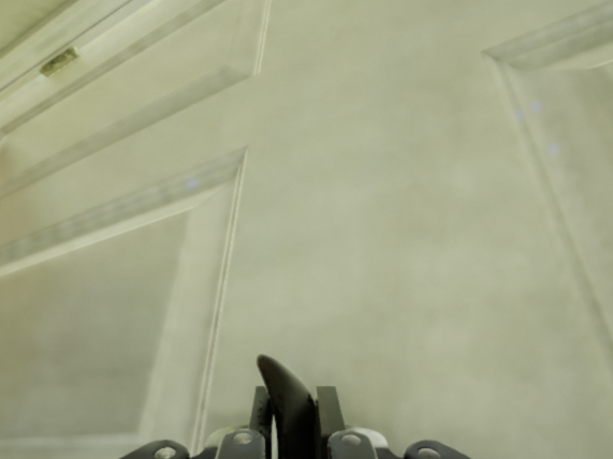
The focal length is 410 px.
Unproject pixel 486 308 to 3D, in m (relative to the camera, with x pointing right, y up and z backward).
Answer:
(0.075, -0.033, -0.173)

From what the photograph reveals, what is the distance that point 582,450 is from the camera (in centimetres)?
13.5

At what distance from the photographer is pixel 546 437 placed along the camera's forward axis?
14.1 centimetres

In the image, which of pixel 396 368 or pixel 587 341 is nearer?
pixel 587 341

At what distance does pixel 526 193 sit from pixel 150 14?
676mm

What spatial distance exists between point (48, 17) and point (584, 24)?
0.877 meters

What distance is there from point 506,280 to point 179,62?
1.482ft

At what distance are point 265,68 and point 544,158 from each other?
10.16 inches

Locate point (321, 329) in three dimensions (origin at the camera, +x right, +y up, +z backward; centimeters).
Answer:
(0.7, -5.0, -20.4)

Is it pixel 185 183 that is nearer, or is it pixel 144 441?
pixel 144 441

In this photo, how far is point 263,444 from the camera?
105mm

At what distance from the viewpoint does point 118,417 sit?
0.237 meters

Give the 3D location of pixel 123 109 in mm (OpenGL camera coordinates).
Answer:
(-223, 146, -498)

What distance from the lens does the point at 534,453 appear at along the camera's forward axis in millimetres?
140

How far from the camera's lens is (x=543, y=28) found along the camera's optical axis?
0.798 feet

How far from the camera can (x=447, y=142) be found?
23.1 cm

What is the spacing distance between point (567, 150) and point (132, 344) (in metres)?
0.274

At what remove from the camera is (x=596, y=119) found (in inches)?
7.94

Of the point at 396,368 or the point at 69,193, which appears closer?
the point at 396,368

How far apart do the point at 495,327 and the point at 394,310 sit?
4.3 cm

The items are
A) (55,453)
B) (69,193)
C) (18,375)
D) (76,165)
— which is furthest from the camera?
(76,165)

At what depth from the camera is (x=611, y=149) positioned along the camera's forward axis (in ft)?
0.625

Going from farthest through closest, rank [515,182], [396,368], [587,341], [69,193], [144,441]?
[69,193] → [144,441] → [515,182] → [396,368] → [587,341]
